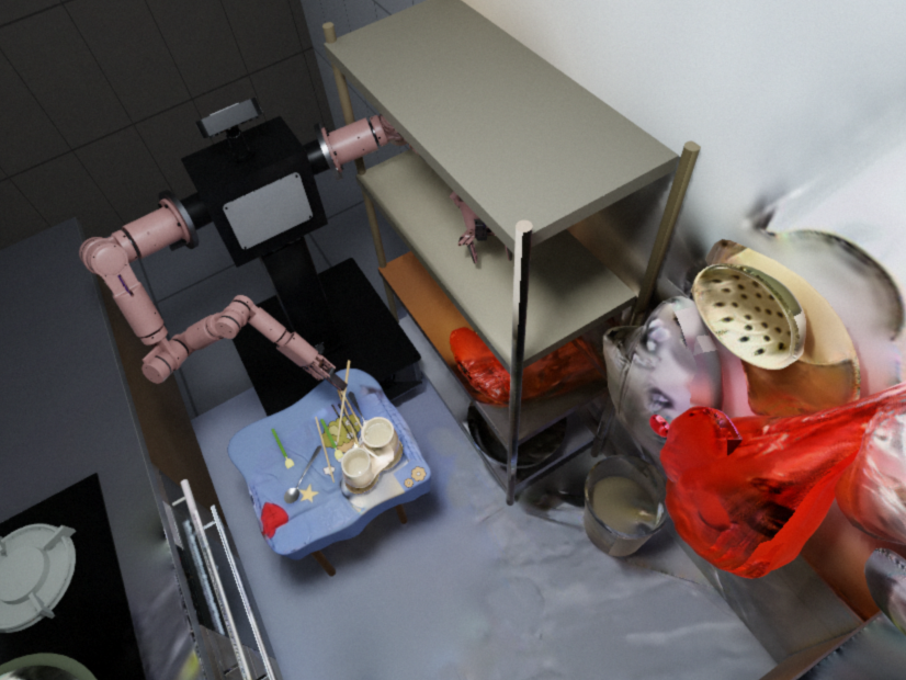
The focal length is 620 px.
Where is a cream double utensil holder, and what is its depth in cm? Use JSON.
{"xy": [372, 462], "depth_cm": 165.8}
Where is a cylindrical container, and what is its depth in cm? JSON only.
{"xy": [637, 496], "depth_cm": 193.1}
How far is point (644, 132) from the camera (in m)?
1.203
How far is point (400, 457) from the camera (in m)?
1.743
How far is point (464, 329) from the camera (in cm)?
199.4
